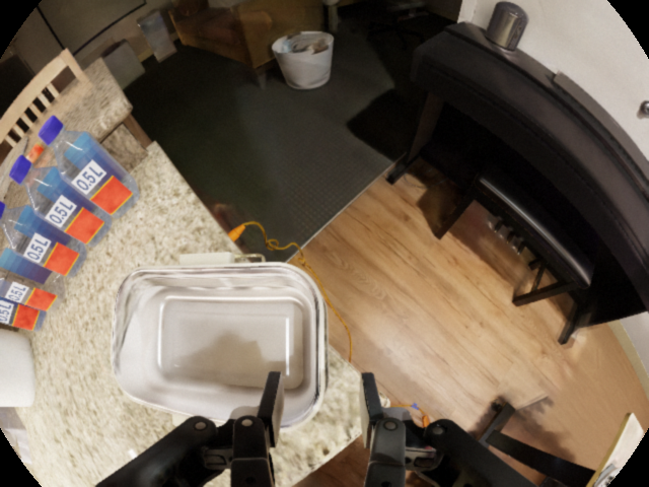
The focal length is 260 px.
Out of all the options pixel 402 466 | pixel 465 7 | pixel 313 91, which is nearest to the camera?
pixel 402 466

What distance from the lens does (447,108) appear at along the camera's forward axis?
1.01m

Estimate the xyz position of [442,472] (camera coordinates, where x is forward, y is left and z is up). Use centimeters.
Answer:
(6.7, -4.8, -9.2)

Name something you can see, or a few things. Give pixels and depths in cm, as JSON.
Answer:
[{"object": "water bottle", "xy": [112, 197], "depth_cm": 25.7}, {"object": "piano bench", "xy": [529, 202], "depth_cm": 65.8}, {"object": "white bin", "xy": [313, 55], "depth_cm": 134.6}, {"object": "short cylinder", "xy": [506, 29], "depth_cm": 47.2}]

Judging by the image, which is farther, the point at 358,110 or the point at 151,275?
the point at 358,110

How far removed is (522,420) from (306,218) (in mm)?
1519

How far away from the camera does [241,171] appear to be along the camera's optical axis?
53.87 inches

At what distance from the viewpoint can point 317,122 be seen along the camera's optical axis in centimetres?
147.9

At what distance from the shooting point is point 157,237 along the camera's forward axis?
27.6 centimetres

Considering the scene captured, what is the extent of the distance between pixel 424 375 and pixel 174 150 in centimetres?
197.6

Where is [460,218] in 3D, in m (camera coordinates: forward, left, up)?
(1.188, -0.699, 0.127)

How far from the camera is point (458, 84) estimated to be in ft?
1.90

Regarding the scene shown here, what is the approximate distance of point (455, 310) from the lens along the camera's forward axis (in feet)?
3.36

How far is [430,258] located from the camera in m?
1.12

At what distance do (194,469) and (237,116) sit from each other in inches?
73.59

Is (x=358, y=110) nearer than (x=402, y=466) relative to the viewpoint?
No

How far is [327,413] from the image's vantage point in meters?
0.20

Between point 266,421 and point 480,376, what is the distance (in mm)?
1211
